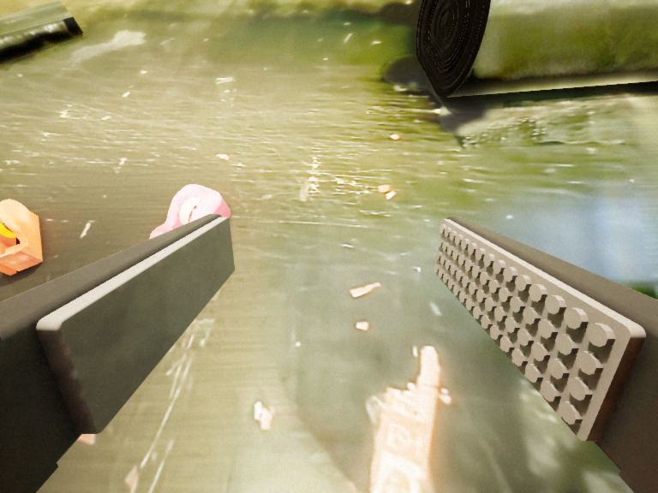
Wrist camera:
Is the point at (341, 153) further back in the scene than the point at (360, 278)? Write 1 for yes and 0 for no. 1
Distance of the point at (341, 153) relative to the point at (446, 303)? As the crow flies, the point at (446, 303) to the point at (341, 153) is 28.2 cm.
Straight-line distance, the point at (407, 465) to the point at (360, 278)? As the crow flies, the point at (407, 465) to the point at (360, 278) is 18.9 cm.
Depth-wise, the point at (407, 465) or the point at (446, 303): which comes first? From the camera's viewpoint, the closer of the point at (407, 465) and the point at (446, 303) is the point at (407, 465).
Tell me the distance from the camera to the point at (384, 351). In camera coordinates, the point at (384, 351) has a depth of 30.2 cm.
